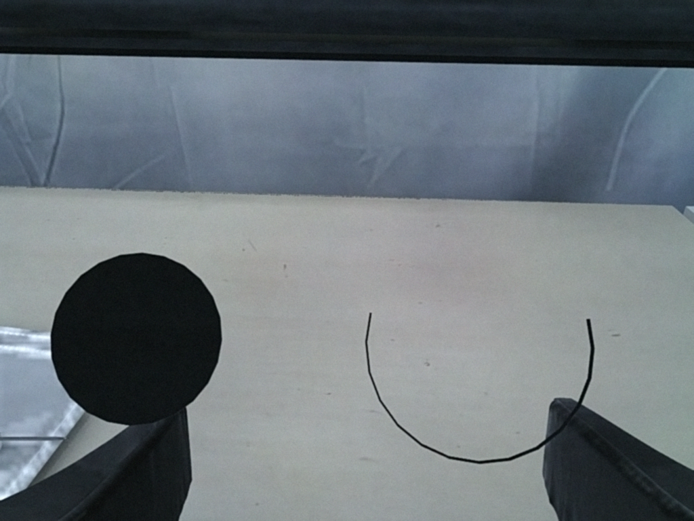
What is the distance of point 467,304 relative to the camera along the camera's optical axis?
0.502 m

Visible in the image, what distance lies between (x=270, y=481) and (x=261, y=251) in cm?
28.4

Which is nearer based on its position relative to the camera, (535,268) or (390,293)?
(390,293)

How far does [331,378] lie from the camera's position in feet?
1.361

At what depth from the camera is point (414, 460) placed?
1.152ft

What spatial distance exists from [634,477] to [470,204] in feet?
2.018

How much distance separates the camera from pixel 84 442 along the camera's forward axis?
0.357 m

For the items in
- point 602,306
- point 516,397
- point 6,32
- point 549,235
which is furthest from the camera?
point 549,235

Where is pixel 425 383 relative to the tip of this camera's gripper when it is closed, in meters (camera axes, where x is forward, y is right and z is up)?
(0.276, 0.052, -0.047)

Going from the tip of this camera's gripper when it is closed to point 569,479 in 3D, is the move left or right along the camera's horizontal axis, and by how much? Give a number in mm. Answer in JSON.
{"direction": "right", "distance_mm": 42}

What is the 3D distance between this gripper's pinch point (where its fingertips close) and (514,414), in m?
0.280

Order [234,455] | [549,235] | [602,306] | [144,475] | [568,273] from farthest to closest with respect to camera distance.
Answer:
[549,235] → [568,273] → [602,306] → [234,455] → [144,475]

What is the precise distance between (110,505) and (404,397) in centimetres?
32.1

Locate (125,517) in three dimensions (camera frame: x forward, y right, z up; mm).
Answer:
(99, -38, -45)

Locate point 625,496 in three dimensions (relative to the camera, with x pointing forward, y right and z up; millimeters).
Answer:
(98, 48, -41)

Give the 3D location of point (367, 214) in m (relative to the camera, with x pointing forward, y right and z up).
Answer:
(0.663, 0.024, 0.054)

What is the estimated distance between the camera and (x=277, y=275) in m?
0.539

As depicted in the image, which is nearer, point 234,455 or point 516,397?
point 234,455

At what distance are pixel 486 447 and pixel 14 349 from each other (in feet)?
1.142

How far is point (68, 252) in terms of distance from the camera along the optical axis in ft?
1.867

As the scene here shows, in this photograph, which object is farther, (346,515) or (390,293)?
(390,293)

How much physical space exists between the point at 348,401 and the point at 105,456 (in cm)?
30.0

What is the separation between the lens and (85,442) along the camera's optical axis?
0.358 m

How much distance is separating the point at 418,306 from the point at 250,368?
0.159 m

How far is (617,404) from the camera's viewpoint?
0.398 metres

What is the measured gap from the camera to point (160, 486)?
116mm

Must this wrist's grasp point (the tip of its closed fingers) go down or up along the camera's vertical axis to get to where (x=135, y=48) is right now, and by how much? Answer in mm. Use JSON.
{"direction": "up", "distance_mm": 49}
